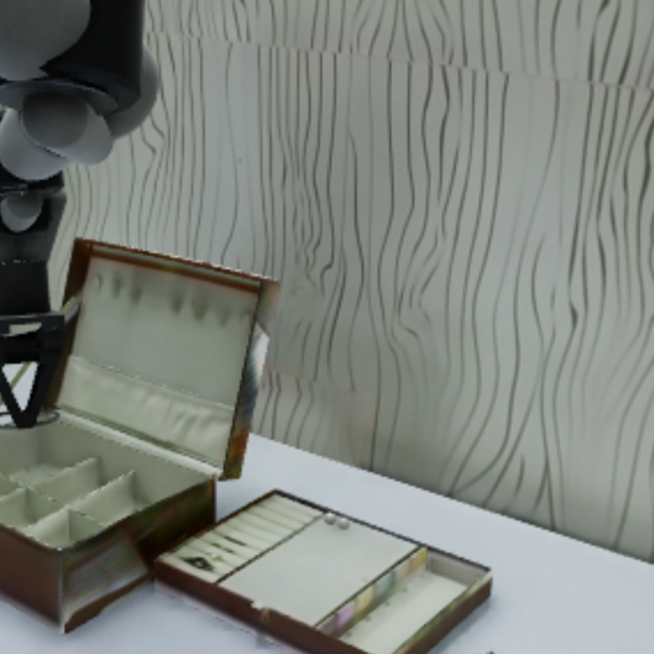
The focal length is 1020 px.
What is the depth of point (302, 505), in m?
0.904
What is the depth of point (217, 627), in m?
0.759
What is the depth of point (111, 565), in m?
0.770
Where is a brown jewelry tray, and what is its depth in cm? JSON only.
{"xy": [279, 542], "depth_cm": 83.3}
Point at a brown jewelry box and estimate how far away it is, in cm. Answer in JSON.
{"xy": [102, 477], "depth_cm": 94.8}
